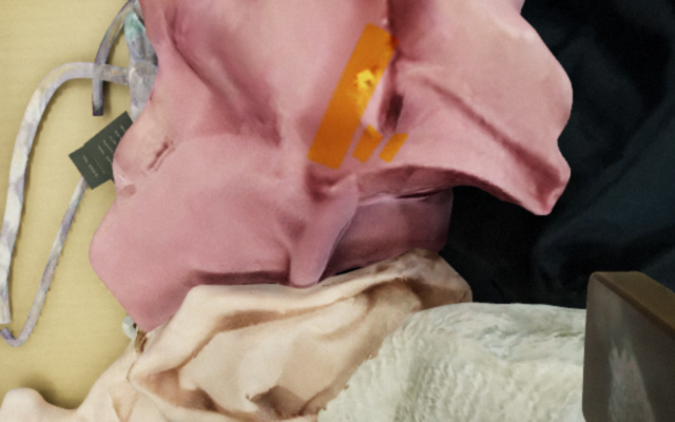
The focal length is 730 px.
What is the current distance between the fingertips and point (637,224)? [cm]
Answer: Something like 18.0 cm.
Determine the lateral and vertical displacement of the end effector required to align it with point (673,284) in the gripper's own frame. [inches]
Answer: It's 5.2 in to the right and 1.3 in down in the gripper's frame.
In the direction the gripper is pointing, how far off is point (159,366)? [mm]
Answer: Around 165 mm to go.
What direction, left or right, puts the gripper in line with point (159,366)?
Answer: Left, that's it.
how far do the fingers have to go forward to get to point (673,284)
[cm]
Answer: Something like 14.8 cm.
